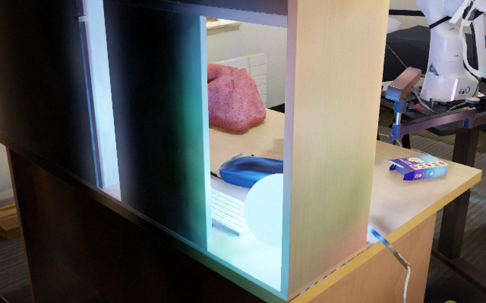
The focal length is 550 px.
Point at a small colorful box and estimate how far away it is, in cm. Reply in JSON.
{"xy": [423, 163], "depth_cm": 143.5}
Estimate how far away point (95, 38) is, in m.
1.217
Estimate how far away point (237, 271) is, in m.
1.033
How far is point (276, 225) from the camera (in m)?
1.023
